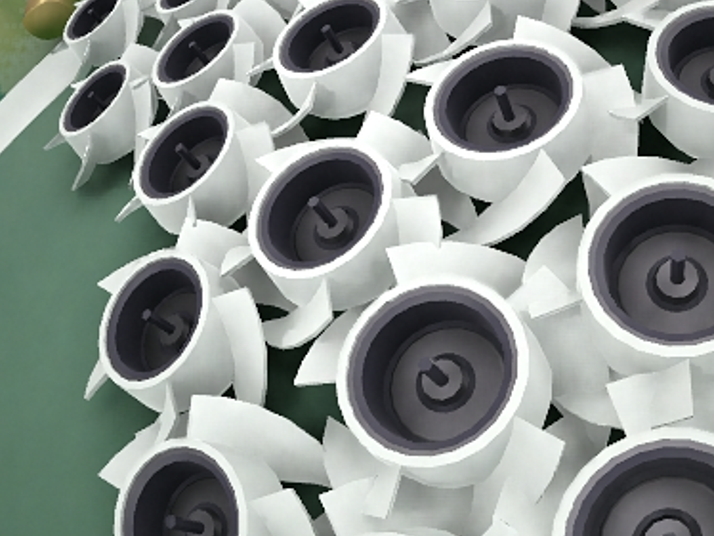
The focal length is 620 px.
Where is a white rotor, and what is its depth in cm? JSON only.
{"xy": [510, 123], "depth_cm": 9.8}
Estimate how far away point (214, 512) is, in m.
0.079
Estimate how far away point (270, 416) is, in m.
0.085
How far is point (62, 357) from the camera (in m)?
0.118
